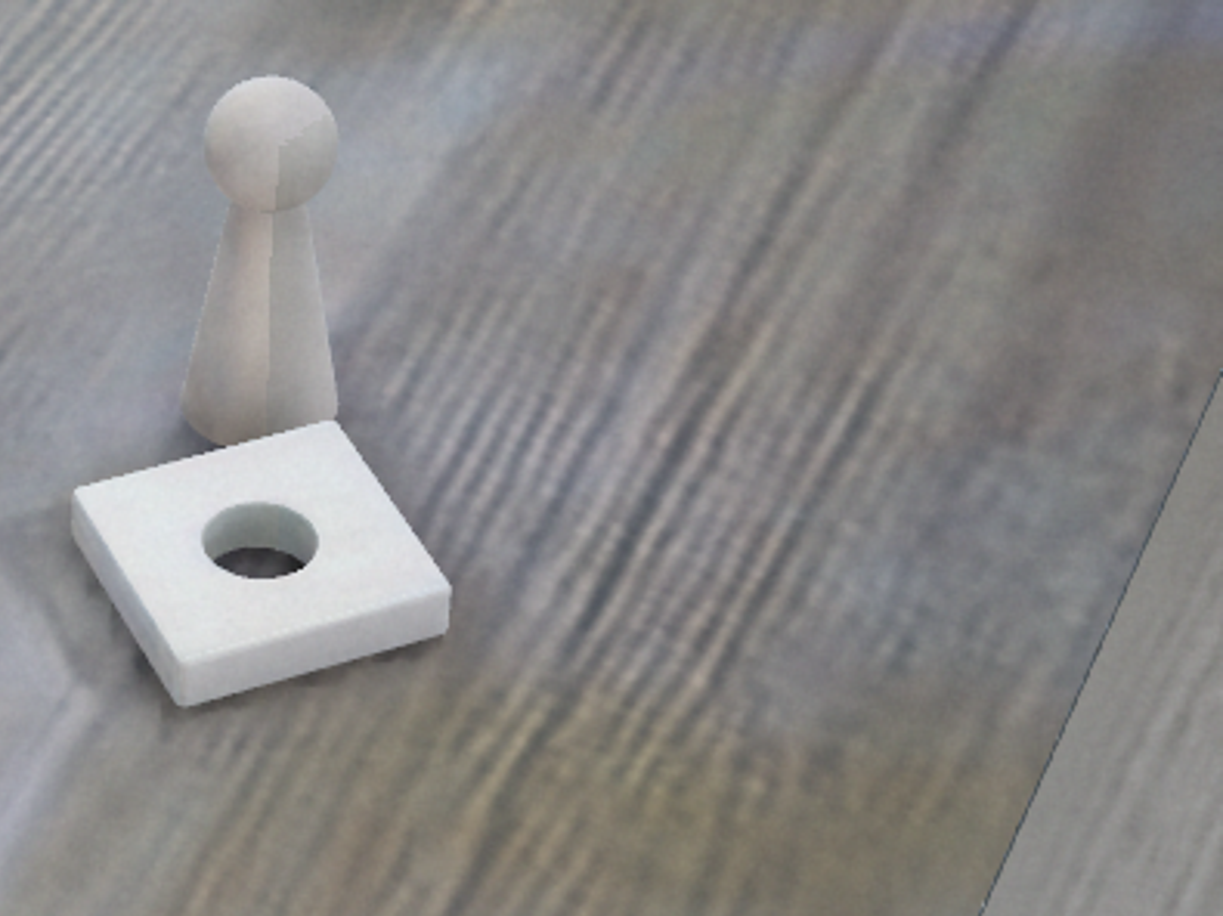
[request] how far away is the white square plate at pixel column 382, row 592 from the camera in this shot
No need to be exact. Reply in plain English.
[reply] The camera sees the white square plate at pixel column 382, row 592 at a depth of 0.84 meters.
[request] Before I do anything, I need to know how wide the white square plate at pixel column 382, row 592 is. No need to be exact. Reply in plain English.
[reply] The physical width of the white square plate at pixel column 382, row 592 comes out to 0.05 meters.
